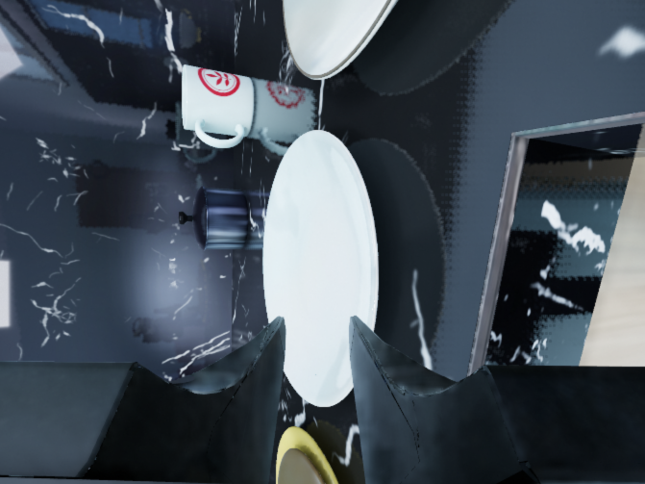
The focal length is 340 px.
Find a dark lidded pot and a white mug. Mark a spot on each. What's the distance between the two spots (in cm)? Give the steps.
Dark lidded pot: pixel (234, 217), depth ~ 56.9 cm
White mug: pixel (204, 92), depth ~ 49.3 cm
Offset across the image ~ 16.9 cm
Depth offset = 56.9 - 49.3 = 7.6 cm
Distance = sqrt(offset across the image**2 + depth offset**2) = sqrt(16.9**2 + 7.6**2) = 18.5 cm
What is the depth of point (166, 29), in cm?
58.9
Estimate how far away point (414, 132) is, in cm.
20.6
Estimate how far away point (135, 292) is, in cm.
66.8
